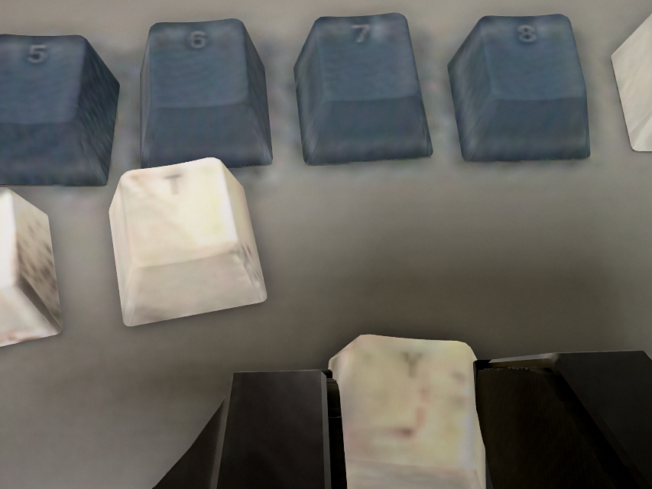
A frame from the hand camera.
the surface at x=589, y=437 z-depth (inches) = 2.3
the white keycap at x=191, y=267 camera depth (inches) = 4.4
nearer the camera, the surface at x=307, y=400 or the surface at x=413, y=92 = surface at x=307, y=400
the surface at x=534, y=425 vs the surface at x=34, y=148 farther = surface at x=34, y=148
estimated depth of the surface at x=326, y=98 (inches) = 4.8
